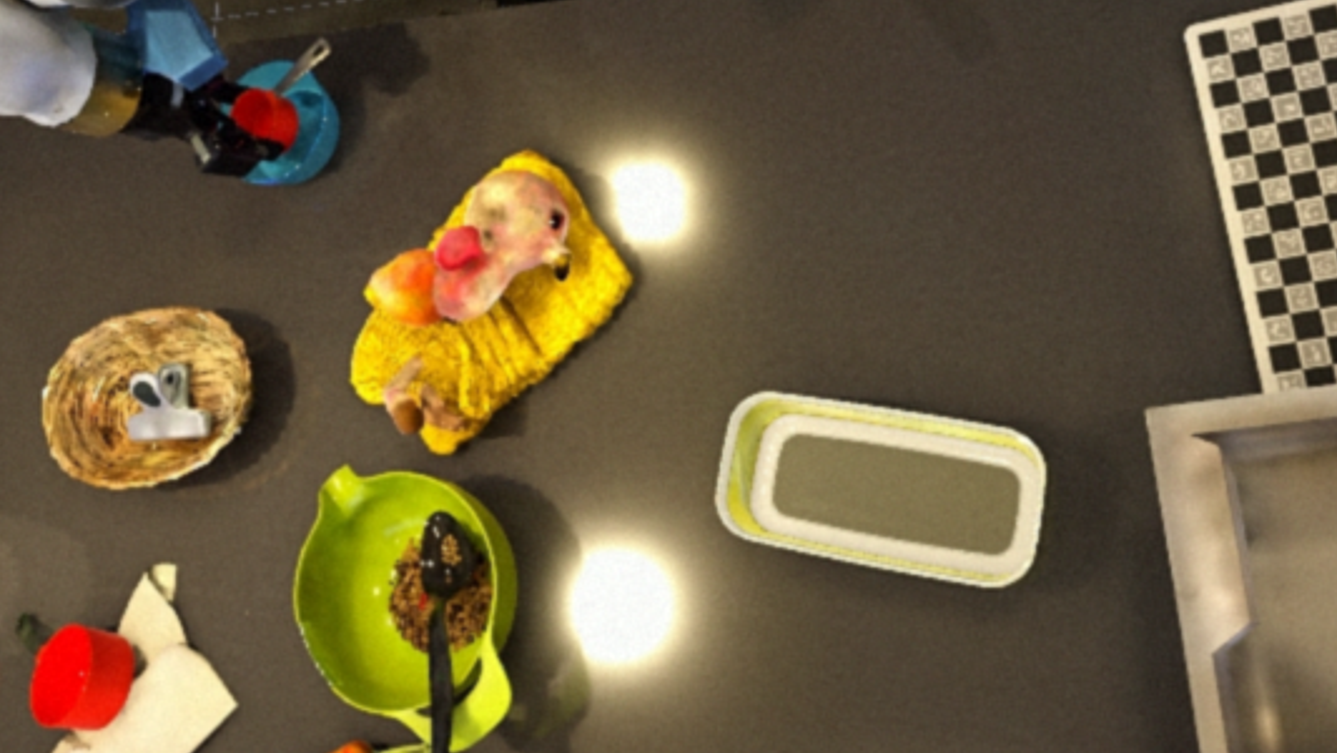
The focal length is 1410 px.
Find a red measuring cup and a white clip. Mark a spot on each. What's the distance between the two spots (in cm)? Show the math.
Red measuring cup: at (259, 114), depth: about 135.5 cm
White clip: at (166, 405), depth: about 130.5 cm
Difference across the image: about 28.3 cm
Depth difference = 135.5 - 130.5 = 5.0 cm
Distance = sqrt(difference across the image^2 + depth difference^2) = sqrt(28.3^2 + 5.0^2) = 28.7 cm
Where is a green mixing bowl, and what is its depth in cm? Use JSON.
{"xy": [359, 593], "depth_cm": 120.3}
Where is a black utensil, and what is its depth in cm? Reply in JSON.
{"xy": [437, 540], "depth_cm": 119.9}
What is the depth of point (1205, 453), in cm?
86.4
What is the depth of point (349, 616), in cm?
119.3
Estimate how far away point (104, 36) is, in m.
1.14
